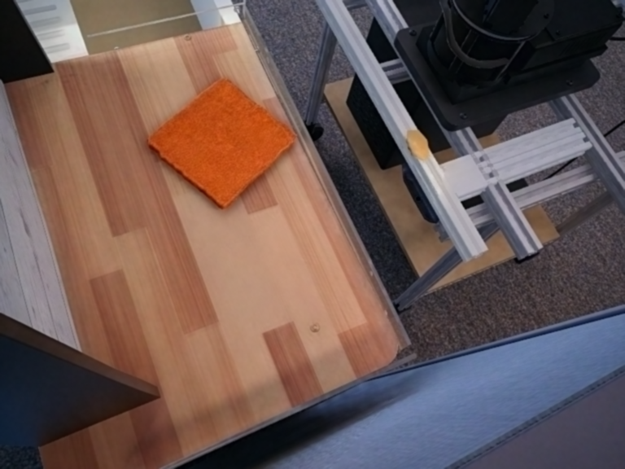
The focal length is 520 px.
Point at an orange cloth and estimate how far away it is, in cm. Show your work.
Pixel: (244, 137)
Opposite edges: (186, 105), (257, 176)
Apparent size = √((257 − 186)² + (176 − 105)²) = 100 px
Real size ≈ 10.2 cm
Distance = focal length × real size / apparent size = 520 × 10.2 / 100 = 53.0 cm
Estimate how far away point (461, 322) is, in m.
1.043
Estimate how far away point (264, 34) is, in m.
1.257
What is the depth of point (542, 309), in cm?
108.1
